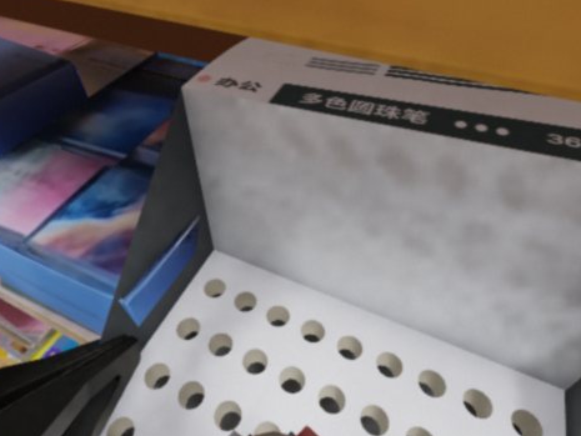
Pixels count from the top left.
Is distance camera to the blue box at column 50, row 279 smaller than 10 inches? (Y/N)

Y.

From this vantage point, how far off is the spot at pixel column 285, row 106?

13.4 centimetres.

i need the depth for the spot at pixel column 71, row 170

20.6 centimetres.

